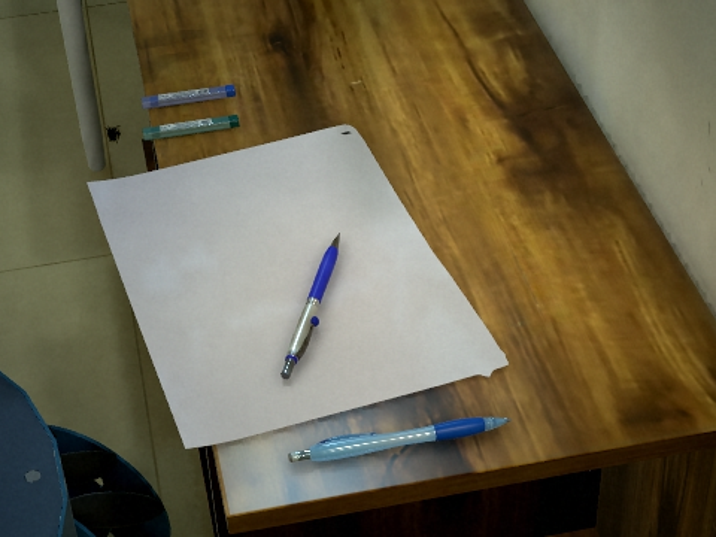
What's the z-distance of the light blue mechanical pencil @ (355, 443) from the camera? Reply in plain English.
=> 0.908 m.
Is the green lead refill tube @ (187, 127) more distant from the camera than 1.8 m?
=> no
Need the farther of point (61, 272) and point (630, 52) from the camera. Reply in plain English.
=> It would be point (61, 272).
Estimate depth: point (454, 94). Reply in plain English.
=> That's 1.219 m.
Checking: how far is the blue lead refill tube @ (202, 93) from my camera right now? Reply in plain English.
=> Depth: 1.222 m.
